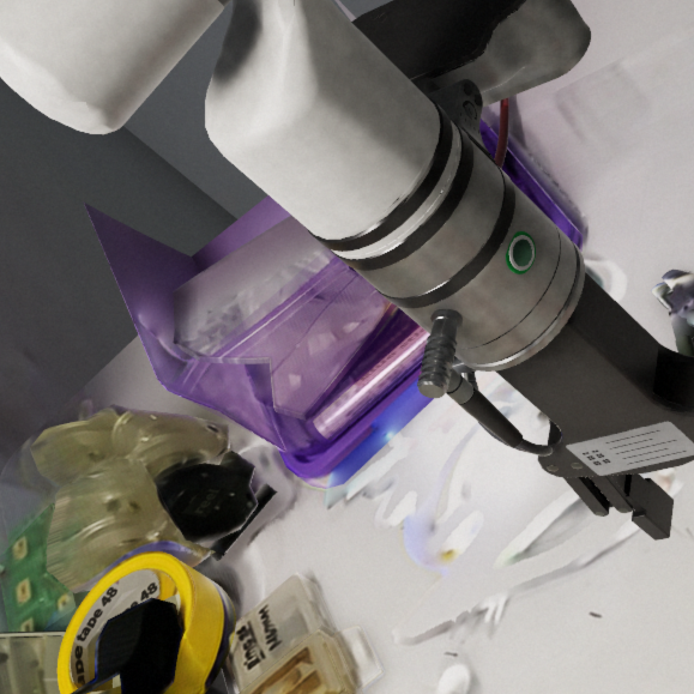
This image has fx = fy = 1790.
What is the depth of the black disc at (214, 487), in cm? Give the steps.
Actual size ≈ 5.2 cm
Edge pixels: (180, 529), (241, 457)
Size in pixels = √((241 - 180)² + (529 - 457)²) = 94 px
Depth = focal length × actual size / size in pixels = 1790 × 5.2 / 94 = 99.0 cm
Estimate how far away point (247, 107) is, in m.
0.536
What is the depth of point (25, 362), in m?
1.413
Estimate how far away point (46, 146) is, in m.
1.836
